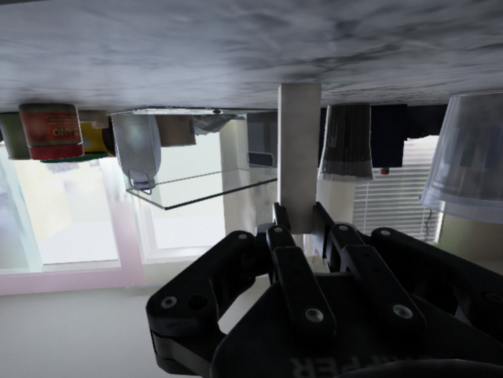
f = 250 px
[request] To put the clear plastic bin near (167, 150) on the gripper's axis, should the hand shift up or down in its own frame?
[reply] up
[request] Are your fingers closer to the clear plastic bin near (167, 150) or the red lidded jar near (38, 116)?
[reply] clear plastic bin
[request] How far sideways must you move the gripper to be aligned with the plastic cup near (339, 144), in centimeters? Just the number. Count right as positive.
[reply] 10.8
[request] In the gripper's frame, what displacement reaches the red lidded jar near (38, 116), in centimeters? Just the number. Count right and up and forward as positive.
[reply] -22.6, 6.2, 8.0
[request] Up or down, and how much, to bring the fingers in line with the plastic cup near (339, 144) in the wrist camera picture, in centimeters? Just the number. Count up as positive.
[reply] 1.1
